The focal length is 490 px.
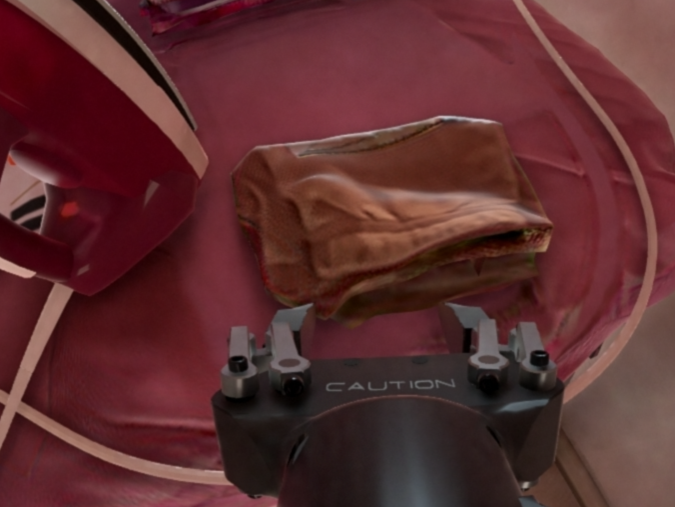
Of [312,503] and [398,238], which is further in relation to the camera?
[398,238]

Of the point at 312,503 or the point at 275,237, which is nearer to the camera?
the point at 312,503

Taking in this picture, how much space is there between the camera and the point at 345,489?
0.214 ft

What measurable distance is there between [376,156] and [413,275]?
0.092m

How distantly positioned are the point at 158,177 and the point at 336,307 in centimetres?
11.1

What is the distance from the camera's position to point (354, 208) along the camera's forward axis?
250 millimetres

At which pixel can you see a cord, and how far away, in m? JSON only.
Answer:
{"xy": [56, 293], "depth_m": 0.235}

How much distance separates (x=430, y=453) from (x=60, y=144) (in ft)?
0.633

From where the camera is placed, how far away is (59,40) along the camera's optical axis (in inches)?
6.38

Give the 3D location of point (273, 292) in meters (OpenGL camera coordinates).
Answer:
(-0.031, -0.019, -0.237)

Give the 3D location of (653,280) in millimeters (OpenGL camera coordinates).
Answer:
(179, -14, -237)

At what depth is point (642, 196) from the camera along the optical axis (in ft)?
0.889

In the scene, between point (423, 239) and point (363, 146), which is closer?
point (423, 239)

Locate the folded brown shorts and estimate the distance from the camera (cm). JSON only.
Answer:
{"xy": [420, 221], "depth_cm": 24.5}

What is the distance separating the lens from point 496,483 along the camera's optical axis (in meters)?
0.067

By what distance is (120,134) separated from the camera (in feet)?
0.664

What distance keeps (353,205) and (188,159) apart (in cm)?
9.4

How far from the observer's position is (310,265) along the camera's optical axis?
240mm

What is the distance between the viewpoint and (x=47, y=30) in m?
0.157
